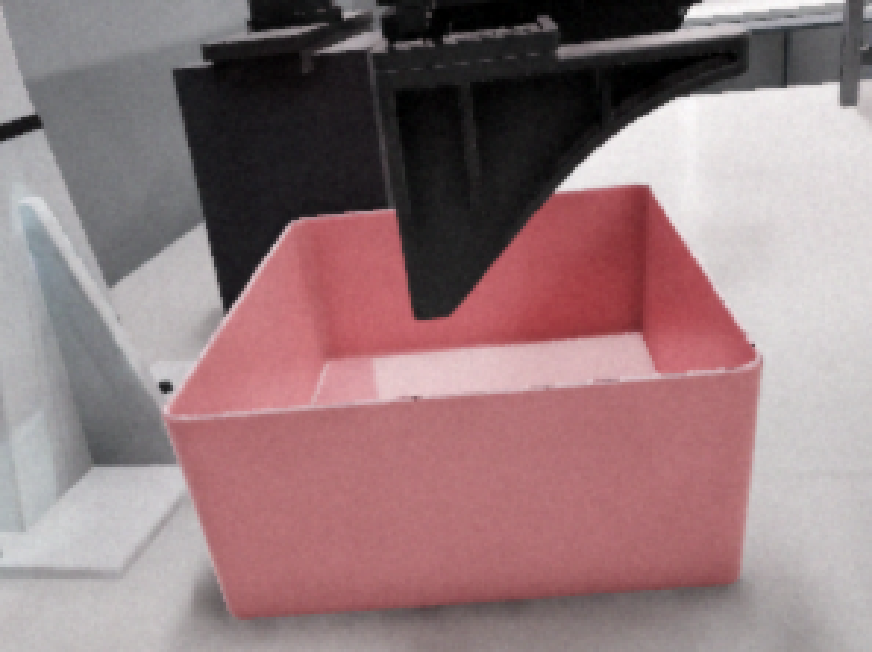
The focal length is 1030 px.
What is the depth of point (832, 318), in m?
0.693
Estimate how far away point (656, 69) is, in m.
0.288
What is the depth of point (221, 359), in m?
0.493
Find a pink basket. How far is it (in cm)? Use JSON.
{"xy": [477, 424], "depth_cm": 39.9}
